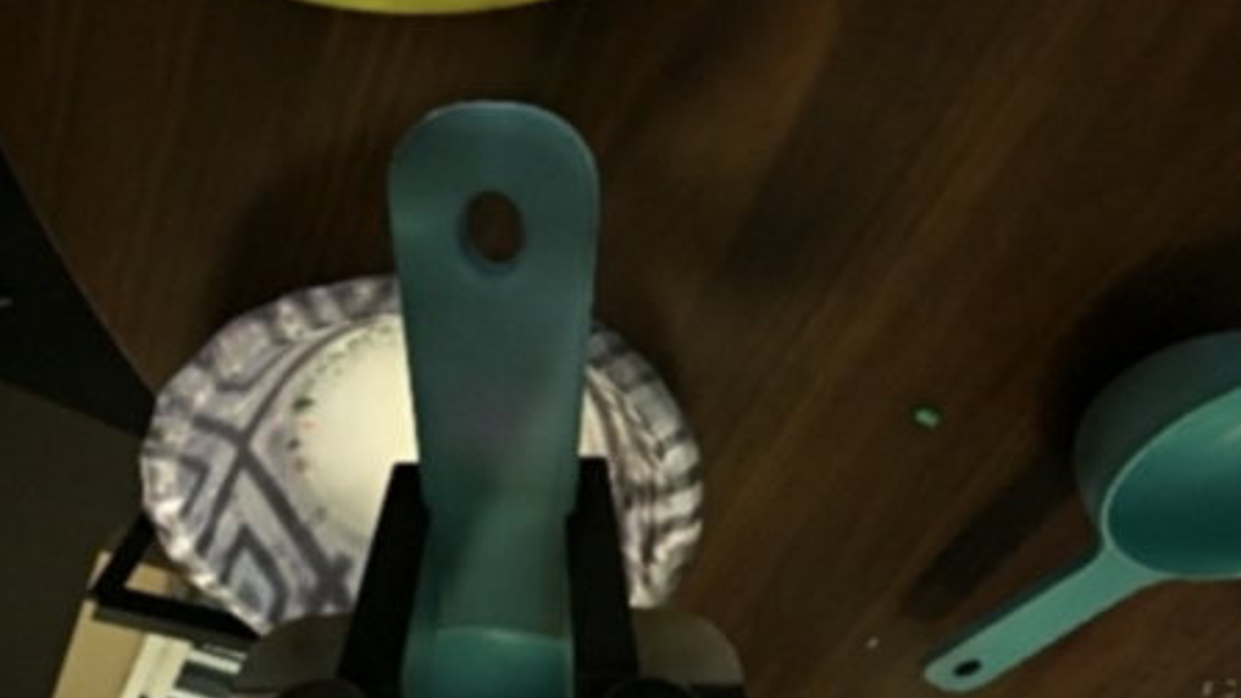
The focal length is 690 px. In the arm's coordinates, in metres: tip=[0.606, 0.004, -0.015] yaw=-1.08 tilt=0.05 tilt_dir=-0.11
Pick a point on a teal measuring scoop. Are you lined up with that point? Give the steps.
Teal measuring scoop: pixel (1200, 472)
Going straight down, the gripper lands at: (503, 323)
Offset right in the picture ≈ 0.225 m
Offset up in the picture ≈ -0.065 m
Picture right, in the arm's axes = (cos(yaw), sin(yaw)) = (cos(-1.08), sin(-1.08)) = (0.471, -0.882)
Picture up, in the arm's axes = (-sin(yaw), cos(yaw)) = (0.882, 0.471)
Move = offset right × picture right + offset up × picture up = 0.225 × (0.471, -0.882) + (-0.065) × (0.882, 0.471) = (0.049, -0.229) m
Goal = tip + move = (0.606, 0.004) + (0.049, -0.229) = (0.655, -0.225) m
Distance to move = √(0.049² + (-0.229)²) = 0.234 m
Lined up (within 0.02 m)? 0.234 ≥ 0.02, so no
